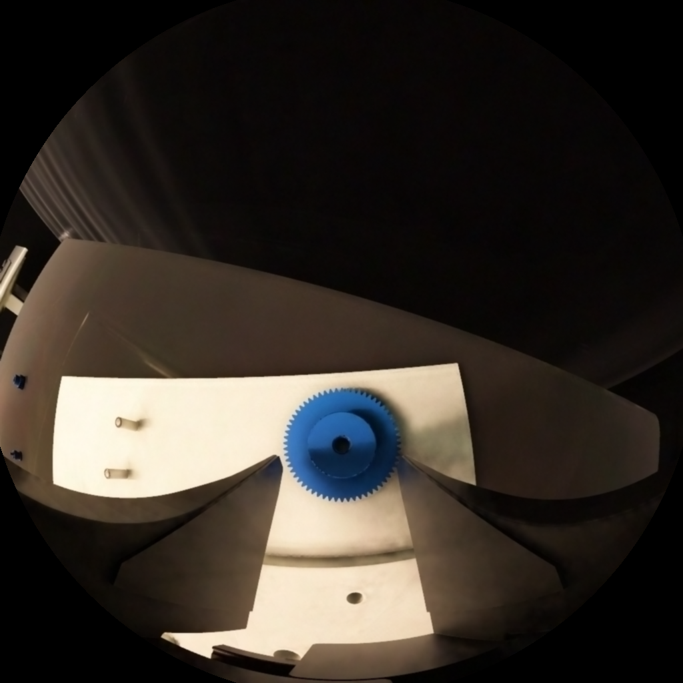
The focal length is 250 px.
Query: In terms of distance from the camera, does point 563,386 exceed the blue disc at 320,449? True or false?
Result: true
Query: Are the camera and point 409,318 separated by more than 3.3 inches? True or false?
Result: true
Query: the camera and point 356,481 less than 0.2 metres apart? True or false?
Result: true
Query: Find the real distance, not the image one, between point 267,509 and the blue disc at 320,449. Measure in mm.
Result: 40 millimetres
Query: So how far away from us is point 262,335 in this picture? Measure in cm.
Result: 16.5 centimetres
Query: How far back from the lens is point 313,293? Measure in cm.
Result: 17.9 centimetres
